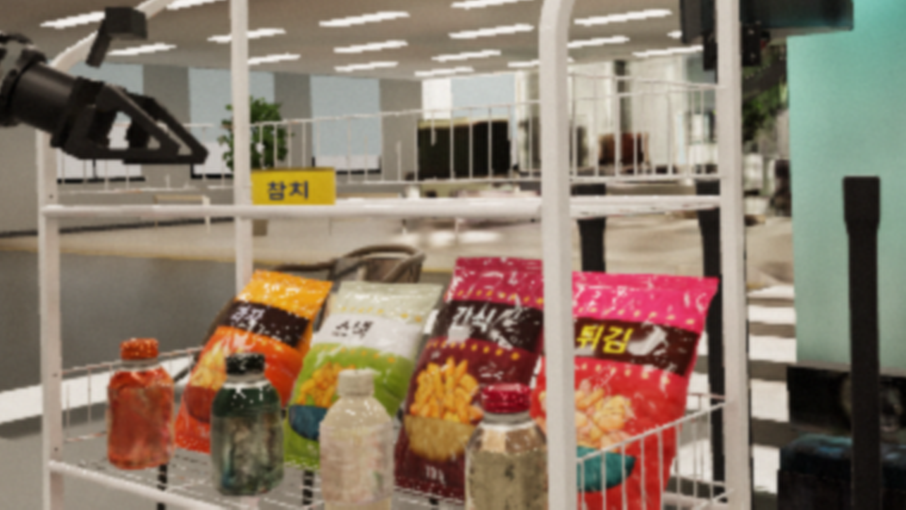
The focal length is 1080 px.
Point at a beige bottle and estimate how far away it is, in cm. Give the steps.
Position in the image: (361, 465)
Opposite edges: (319, 452), (393, 452)
Size in pixels = 393 - 319 = 74 px
Actual size ~ 6.2 cm
Depth = focal length * actual size / size in pixels = 1080 * 6.2 / 74 = 90.5 cm
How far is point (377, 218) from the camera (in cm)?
83.9
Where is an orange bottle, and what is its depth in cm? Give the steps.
Position in the image: (132, 427)
Opposite edges: (137, 360), (141, 469)
Size in pixels = sqrt((141 - 137)**2 + (469 - 360)**2) = 109 px
Actual size ~ 11.1 cm
Depth = focal length * actual size / size in pixels = 1080 * 11.1 / 109 = 110.0 cm
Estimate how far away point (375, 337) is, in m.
1.116
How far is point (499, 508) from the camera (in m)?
0.804
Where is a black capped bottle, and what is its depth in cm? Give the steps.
Position in the image: (249, 461)
Opposite edges: (246, 374), (246, 495)
Size in pixels = 495 - 374 = 121 px
Actual size ~ 11.0 cm
Depth = focal length * actual size / size in pixels = 1080 * 11.0 / 121 = 98.2 cm
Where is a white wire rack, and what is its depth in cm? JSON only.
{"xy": [554, 184], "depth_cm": 72.0}
